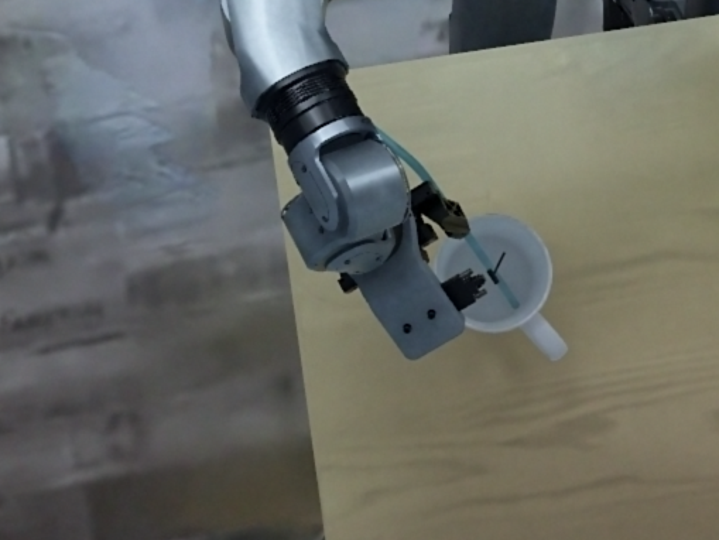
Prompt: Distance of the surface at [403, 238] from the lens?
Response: Somewhere near 106.7 centimetres.

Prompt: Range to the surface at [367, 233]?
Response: The surface at [367, 233] sits about 96.0 centimetres away.

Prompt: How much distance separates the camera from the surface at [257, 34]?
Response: That's 96.8 centimetres.

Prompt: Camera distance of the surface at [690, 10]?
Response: The camera is 157.8 centimetres from the surface at [690, 10].

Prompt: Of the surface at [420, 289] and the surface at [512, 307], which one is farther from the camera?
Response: The farther one is the surface at [512, 307].

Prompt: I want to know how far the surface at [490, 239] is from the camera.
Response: The camera is 135.6 centimetres from the surface at [490, 239].

